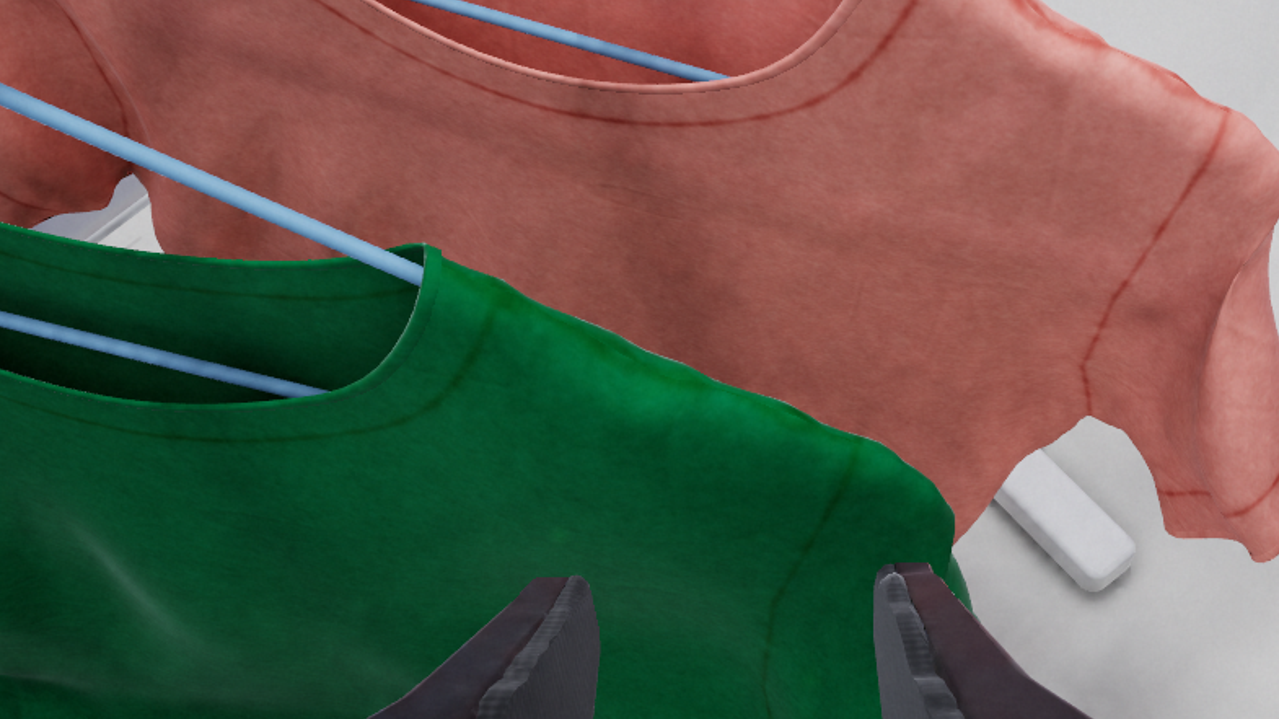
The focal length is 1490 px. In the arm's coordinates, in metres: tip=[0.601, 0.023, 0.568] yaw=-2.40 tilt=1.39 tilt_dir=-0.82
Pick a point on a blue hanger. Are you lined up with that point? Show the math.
Blue hanger: pixel (331, 240)
Going straight down, the gripper lands: below the image
Error right in the image ≈ -0.086 m
Error up in the image ≈ 0.118 m
Image right, in the arm's axes = (cos(yaw), sin(yaw)) = (cos(-2.40), sin(-2.40)) = (-0.737, -0.675)
Image up, in the arm's axes = (-sin(yaw), cos(yaw)) = (0.675, -0.737)
Move = error right × image right + error up × image up = -0.086 × (-0.737, -0.675) + 0.118 × (0.675, -0.737) = (0.143, -0.029) m
Goal = tip + move = (0.601, 0.023) + (0.143, -0.029) = (0.744, -0.006) m
Distance to move = √(0.143² + (-0.029)²) = 0.146 m
Lined up (within 0.02 m)? 0.146 ≥ 0.02, so no
